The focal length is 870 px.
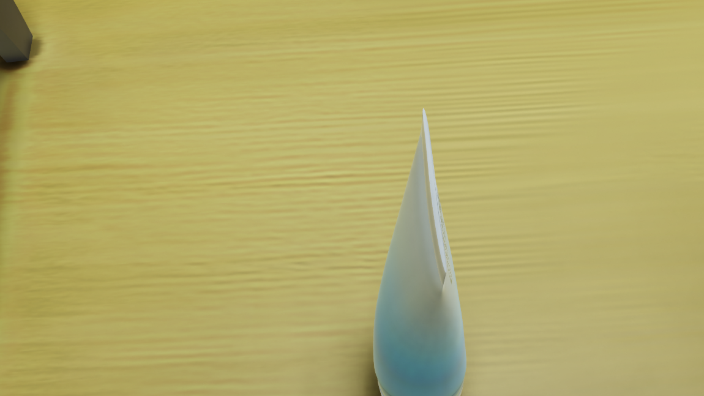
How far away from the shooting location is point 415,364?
27.1 cm

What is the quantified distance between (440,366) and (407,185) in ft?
0.198

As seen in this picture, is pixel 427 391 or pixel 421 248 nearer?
pixel 421 248

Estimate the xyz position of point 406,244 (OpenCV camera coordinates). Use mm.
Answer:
(16, 13, 247)

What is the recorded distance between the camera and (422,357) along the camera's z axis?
0.870 feet

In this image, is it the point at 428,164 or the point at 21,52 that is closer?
the point at 428,164

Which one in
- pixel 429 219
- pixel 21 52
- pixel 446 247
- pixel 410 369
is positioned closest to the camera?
pixel 429 219

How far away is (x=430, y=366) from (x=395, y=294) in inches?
1.14

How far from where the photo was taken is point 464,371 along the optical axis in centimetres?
30.8

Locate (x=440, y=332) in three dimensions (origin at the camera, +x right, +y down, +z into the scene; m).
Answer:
(0.025, 0.038, 0.248)

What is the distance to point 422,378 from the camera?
0.281 meters

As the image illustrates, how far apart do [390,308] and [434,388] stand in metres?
0.042

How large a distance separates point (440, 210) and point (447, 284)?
3.1 centimetres

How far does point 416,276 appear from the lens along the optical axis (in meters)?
0.237

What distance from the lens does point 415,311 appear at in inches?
9.61

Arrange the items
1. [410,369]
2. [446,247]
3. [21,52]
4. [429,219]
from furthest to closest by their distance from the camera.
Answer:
1. [21,52]
2. [410,369]
3. [446,247]
4. [429,219]

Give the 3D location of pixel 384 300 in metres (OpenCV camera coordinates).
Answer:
(0.010, 0.032, 0.273)

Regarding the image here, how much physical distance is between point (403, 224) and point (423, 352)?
4.0cm

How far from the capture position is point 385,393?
0.315 meters

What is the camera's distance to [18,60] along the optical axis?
1.448 ft

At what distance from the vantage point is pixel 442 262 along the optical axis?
0.214 meters

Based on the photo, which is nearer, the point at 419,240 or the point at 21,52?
the point at 419,240

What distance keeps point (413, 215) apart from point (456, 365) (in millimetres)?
67
